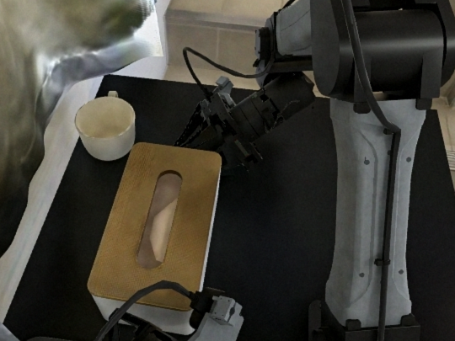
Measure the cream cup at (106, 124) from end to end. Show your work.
Actual span ≈ 10.1 cm
Edges: (94, 98), (122, 156)
Span in pixels = sqrt((122 - 94)^2 + (156 - 98)^2) = 64 px
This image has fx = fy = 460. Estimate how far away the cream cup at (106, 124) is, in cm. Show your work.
Depth = focal length * actual span / span in pixels = 460 * 10.1 / 64 = 72.6 cm
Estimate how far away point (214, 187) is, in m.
0.590
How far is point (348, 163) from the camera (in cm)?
38.2
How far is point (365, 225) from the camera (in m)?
0.378
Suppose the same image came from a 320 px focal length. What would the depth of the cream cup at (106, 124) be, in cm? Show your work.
Depth = focal length * actual span / span in pixels = 320 * 10.1 / 64 = 50.5 cm
